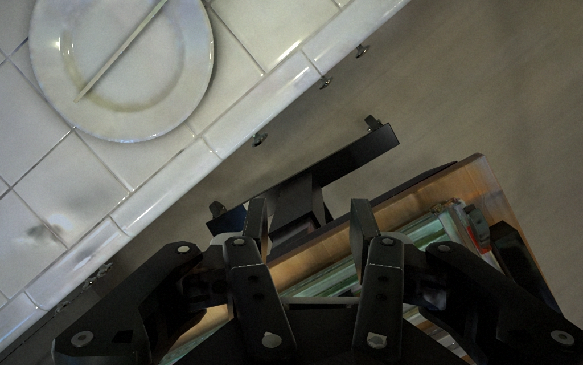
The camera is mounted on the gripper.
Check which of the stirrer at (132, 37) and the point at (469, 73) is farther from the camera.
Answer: The point at (469, 73) is the more distant one.
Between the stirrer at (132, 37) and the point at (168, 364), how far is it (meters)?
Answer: Estimated: 0.424 m.
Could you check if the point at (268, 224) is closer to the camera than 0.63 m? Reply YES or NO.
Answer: NO
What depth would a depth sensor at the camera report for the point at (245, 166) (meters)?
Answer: Around 1.528 m.
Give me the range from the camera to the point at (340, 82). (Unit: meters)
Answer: Maybe 1.467 m.
